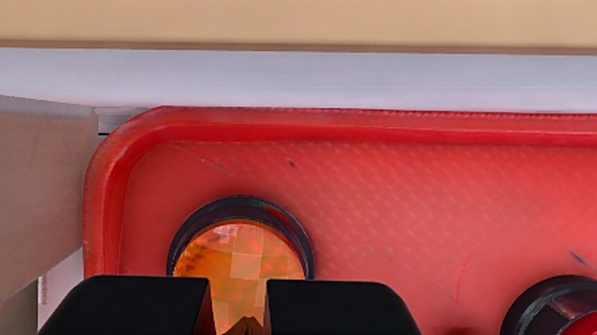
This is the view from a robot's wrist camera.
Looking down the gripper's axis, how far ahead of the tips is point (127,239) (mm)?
49
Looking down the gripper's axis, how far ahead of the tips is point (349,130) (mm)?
60
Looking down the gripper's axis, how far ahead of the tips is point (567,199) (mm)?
58
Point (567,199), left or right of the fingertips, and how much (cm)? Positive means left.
-19.7
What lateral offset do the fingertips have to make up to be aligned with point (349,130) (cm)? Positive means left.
-5.7
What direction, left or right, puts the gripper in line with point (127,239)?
left
